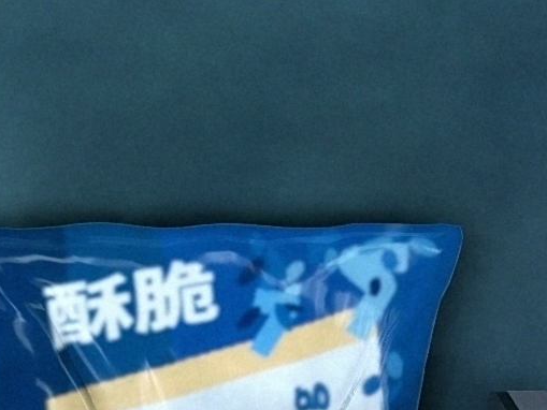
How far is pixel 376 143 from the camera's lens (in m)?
0.184

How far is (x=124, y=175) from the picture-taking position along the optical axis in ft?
0.599

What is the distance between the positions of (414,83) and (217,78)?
0.027 metres

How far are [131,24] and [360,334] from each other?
0.052m

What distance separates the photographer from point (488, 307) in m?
0.192

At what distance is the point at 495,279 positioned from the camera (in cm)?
19.1

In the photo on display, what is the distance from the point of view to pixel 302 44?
0.180 metres

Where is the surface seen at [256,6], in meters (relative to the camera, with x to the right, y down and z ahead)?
(-0.002, -0.027, 0.178)

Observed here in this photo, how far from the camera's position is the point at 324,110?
0.182 m

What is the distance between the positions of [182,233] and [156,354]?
16mm

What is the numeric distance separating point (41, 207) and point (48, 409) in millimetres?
29

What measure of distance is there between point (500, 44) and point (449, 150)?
1.6 cm

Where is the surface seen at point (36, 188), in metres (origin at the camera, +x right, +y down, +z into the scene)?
(-0.033, -0.002, 0.182)

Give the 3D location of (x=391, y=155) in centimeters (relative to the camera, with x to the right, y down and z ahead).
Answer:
(1.6, -0.7, 18.5)

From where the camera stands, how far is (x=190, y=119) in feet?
0.594

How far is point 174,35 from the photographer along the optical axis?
0.178 metres

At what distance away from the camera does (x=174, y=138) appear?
182 millimetres
